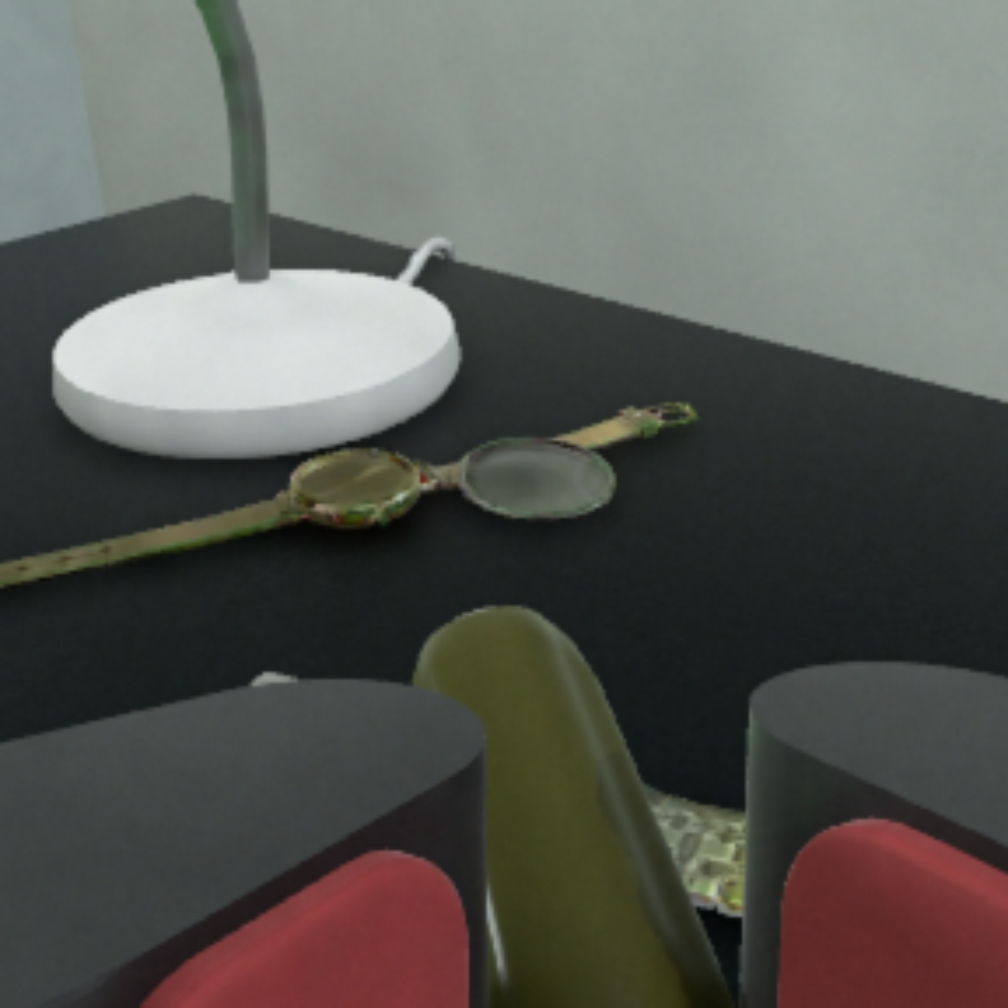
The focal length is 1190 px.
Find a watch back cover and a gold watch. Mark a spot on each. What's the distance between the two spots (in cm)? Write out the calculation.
Watch back cover: pixel (530, 463), depth ≈ 30.0 cm
Gold watch: pixel (323, 495), depth ≈ 28.0 cm
Gap in the image plane ≈ 5.0 cm
Depth gap = 30.0 - 28.0 = 2.0 cm
Straight-line distance = sqrt(gap in the image plane^2 + depth gap^2) = sqrt(5.0^2 + 2.0^2) = 5.4 cm
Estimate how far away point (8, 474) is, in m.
0.31
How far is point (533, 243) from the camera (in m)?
1.02
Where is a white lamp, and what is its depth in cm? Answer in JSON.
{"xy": [232, 376], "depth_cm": 31.6}
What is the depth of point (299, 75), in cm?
113.1
